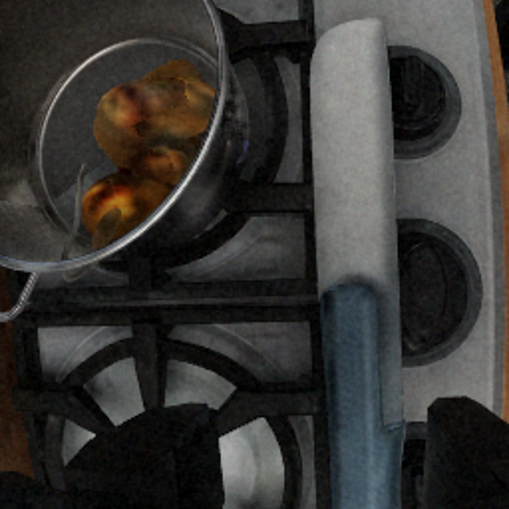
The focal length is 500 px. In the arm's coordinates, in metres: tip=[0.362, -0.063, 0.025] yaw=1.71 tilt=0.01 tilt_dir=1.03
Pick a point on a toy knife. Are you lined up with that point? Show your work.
Toy knife: pixel (335, 120)
Where the gripper would land: (318, 380)
Offset right in the image ≈ 0.005 m
Offset up in the image ≈ 0.096 m
Image right, in the arm's axes = (cos(yaw), sin(yaw)) = (cos(1.71), sin(1.71)) = (-0.139, 0.990)
Image up, in the arm's axes = (-sin(yaw), cos(yaw)) = (-0.990, -0.139)
Move = offset right · image right + offset up · image up = 0.005 · (-0.139, 0.990) + 0.096 · (-0.990, -0.139) = (-0.096, -0.008) m
Goal = tip + move = (0.362, -0.063) + (-0.096, -0.008) = (0.266, -0.071) m
Length of the move = √((-0.096)² + (-0.008)²) = 0.096 m
Lined up (within 0.02 m)? 0.096 ≥ 0.02, so no
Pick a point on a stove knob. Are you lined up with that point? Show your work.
Stove knob: pixel (440, 295)
Where the gripper would land: (318, 380)
Offset right in the image ≈ 0.043 m
Offset up in the image ≈ 0.033 m
Image right, in the arm's axes = (cos(yaw), sin(yaw)) = (cos(1.71), sin(1.71)) = (-0.139, 0.990)
Image up, in the arm's axes = (-sin(yaw), cos(yaw)) = (-0.990, -0.139)
Move = offset right · image right + offset up · image up = 0.043 · (-0.139, 0.990) + 0.033 · (-0.990, -0.139) = (-0.039, 0.038) m
Goal = tip + move = (0.362, -0.063) + (-0.039, 0.038) = (0.323, -0.025) m
Length of the move = √((-0.039)² + 0.038²) = 0.054 m
Lined up (within 0.02 m)? 0.054 ≥ 0.02, so no
